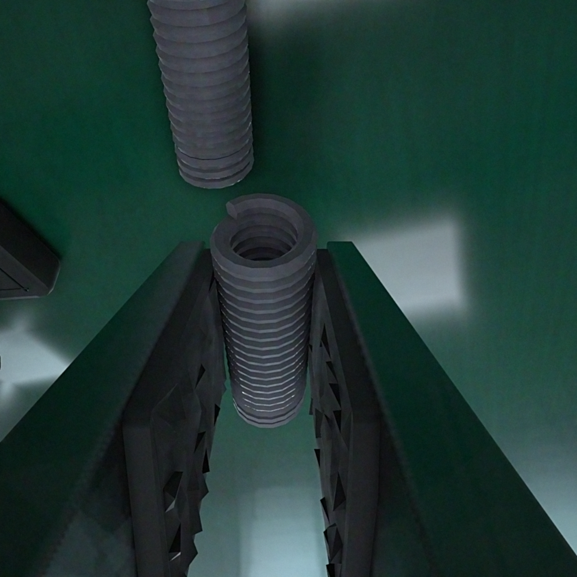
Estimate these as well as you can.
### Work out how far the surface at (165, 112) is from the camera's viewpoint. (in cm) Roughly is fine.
approximately 9 cm

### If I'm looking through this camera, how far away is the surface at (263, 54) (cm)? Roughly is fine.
approximately 8 cm

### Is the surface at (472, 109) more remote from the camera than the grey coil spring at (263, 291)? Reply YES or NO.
YES

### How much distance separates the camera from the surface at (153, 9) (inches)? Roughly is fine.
approximately 3 in

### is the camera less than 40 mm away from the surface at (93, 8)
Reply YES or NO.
NO

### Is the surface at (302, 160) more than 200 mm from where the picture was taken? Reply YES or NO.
NO

